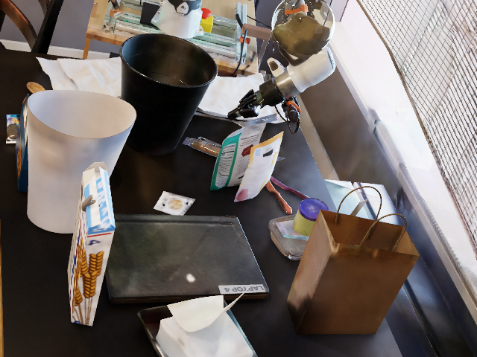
0.55 m of clearance, enough for the brown paper bag?
Yes.
What's the physical length of the brown paper bag?
Approximately 0.35 m.
For the snack box seen at <86, 286> and the black bin seen at <161, 87>, whose distance to the camera is larger?
The black bin.
